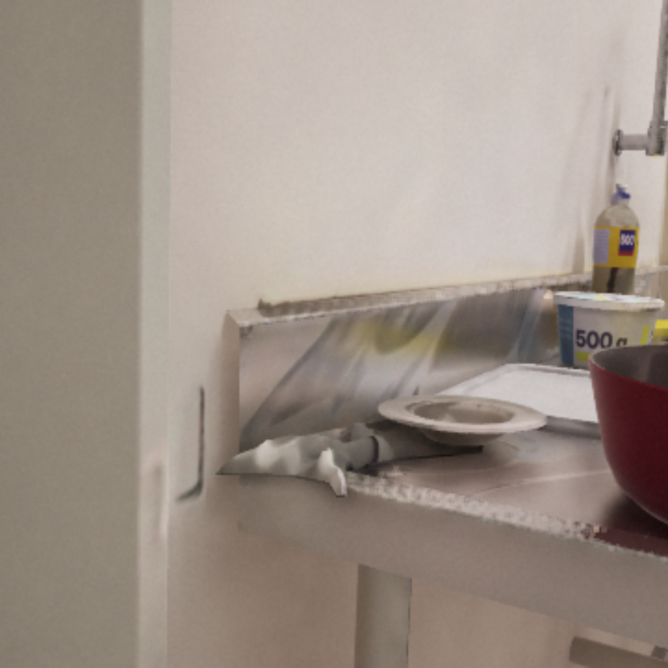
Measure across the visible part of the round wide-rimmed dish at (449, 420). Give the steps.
Physical span ≈ 11.0 cm
Edges: (391, 420), (547, 420)
Span in the image = 547 − 391 = 156 px
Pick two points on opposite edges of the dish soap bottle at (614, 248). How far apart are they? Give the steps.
Physical span ≈ 5.9 cm
Edges: (591, 247), (638, 250)
Span in the image = √((638 − 591)² + (250 − 247)²) = 47 px
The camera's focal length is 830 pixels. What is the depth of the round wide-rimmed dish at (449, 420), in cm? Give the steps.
Depth = focal length × physical span ÷ span in the image = 830 × 11.0 ÷ 156 = 58.5 cm
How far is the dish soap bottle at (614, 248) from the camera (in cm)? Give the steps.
Depth = focal length × physical span ÷ span in the image = 830 × 5.9 ÷ 47 = 104.2 cm
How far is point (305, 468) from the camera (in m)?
0.482
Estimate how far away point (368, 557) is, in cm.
46.5
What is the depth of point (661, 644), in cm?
38.8
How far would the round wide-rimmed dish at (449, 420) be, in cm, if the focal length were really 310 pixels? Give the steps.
Depth = focal length × physical span ÷ span in the image = 310 × 11.0 ÷ 156 = 21.9 cm
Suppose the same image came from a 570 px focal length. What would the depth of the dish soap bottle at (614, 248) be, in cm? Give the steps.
Depth = focal length × physical span ÷ span in the image = 570 × 5.9 ÷ 47 = 71.6 cm
